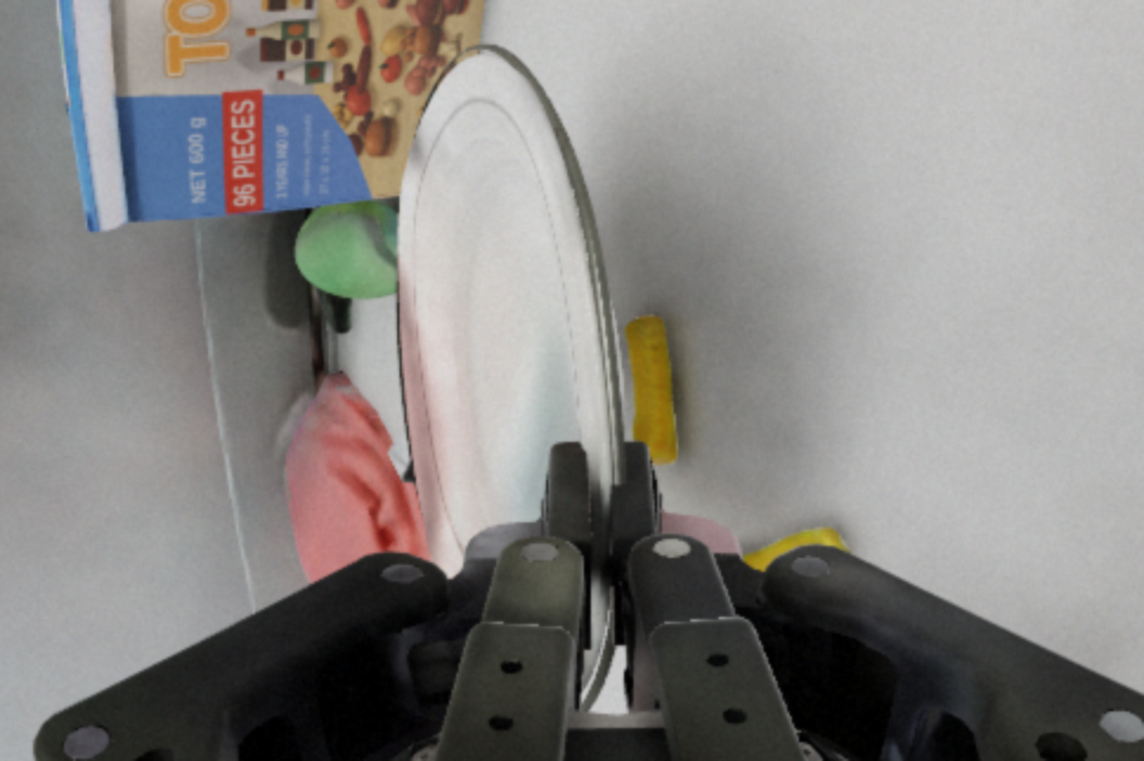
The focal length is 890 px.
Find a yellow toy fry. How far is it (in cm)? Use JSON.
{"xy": [648, 414], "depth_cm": 30.1}
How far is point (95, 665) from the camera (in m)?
0.742
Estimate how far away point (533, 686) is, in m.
0.087
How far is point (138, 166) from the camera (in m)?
0.335
